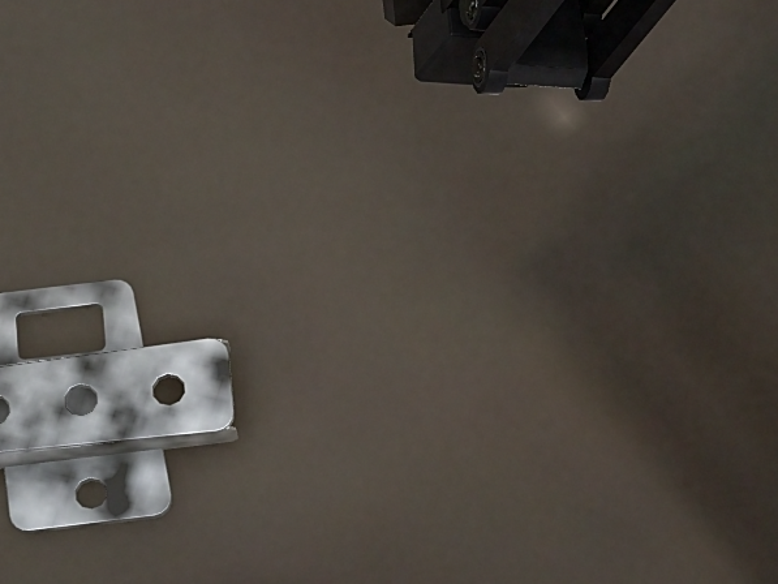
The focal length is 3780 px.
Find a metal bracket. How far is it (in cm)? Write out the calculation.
Pixel: (121, 428)
Opposite edges: (101, 280), (127, 521)
Span in the image = sqrt((127 - 101)**2 + (521 - 280)**2) = 242 px
Physical span ~ 4.1 cm
Distance = focal length * physical span / span in the image = 3780 * 4.1 / 242 = 64.0 cm
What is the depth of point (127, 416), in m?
0.600
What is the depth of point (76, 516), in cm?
59.8
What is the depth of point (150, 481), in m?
0.600
